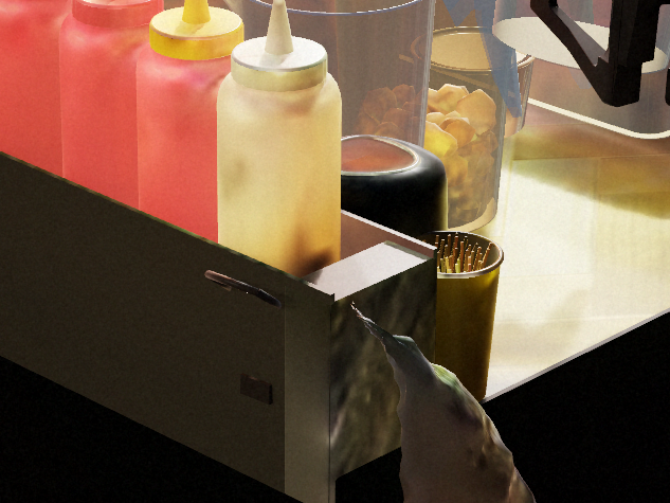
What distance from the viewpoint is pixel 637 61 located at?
142.2cm

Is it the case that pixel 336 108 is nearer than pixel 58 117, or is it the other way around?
pixel 336 108

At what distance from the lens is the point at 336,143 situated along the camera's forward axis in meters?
1.49

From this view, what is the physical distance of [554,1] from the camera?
4.820 feet

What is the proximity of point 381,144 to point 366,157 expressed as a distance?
0.02 metres

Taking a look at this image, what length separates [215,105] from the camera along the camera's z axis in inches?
59.51

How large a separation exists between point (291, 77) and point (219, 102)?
4.1 centimetres

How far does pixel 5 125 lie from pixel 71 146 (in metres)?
0.05

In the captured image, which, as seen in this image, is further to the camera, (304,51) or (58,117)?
(58,117)

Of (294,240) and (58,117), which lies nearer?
(294,240)

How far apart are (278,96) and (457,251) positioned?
0.498 feet

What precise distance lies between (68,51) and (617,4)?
0.982ft

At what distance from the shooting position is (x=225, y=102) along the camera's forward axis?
4.862 feet

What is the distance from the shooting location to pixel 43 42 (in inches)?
62.52

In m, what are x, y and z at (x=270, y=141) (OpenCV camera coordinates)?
(-0.031, -0.052, 1.474)

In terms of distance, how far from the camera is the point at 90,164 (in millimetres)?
1573

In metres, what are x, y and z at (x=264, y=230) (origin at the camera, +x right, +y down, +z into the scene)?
(-0.034, -0.010, 1.494)

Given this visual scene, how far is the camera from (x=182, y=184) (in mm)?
1528

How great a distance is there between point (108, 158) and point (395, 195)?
0.15m

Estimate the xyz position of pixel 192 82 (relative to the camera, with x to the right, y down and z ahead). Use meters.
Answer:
(-0.069, -0.082, 1.506)

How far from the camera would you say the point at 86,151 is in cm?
157.2
